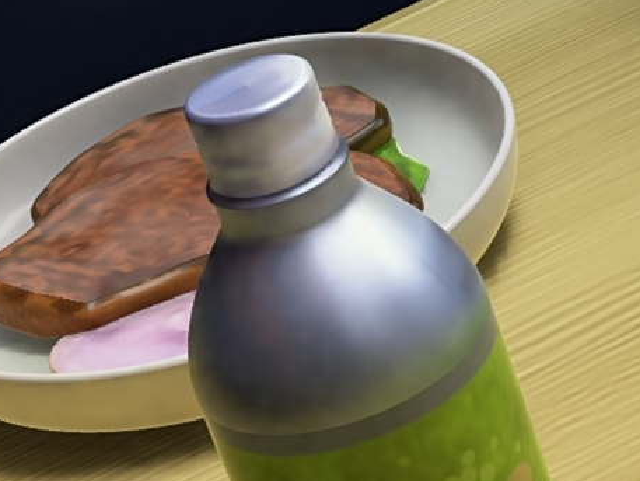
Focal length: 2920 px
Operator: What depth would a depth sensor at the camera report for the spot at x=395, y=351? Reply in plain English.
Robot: In camera coordinates, the spot at x=395, y=351 has a depth of 0.569 meters.
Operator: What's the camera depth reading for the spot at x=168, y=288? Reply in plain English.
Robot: The distance between the lens and the spot at x=168, y=288 is 0.898 meters.
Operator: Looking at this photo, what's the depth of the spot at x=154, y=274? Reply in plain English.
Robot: The distance between the lens and the spot at x=154, y=274 is 0.899 meters.
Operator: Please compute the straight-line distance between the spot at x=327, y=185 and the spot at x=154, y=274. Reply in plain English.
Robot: The distance of the spot at x=327, y=185 from the spot at x=154, y=274 is about 0.334 meters.
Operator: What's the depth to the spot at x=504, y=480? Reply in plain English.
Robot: In this image, the depth of the spot at x=504, y=480 is roughly 0.592 meters.
